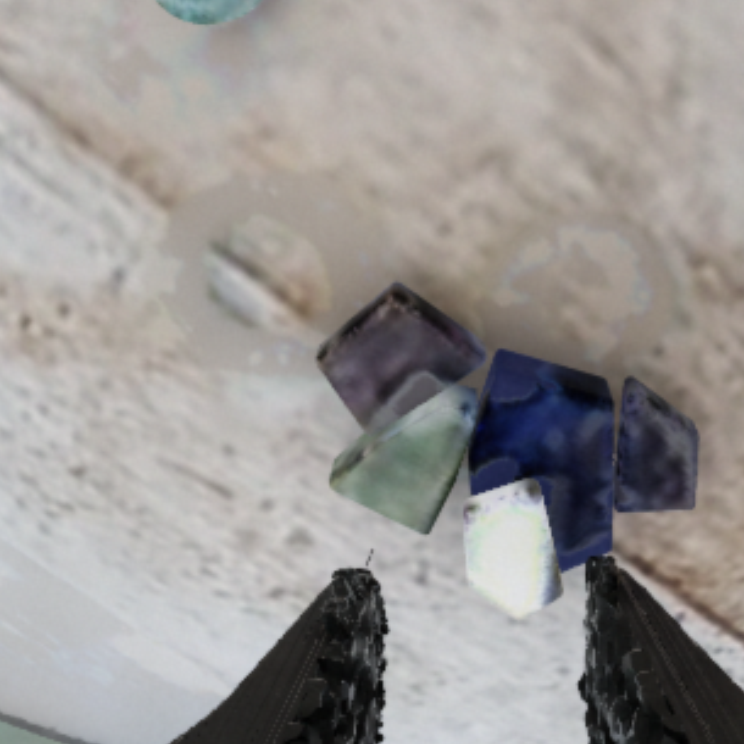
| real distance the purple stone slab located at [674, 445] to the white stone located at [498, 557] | 2.8 centimeters |
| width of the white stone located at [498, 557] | 1.2 centimeters |
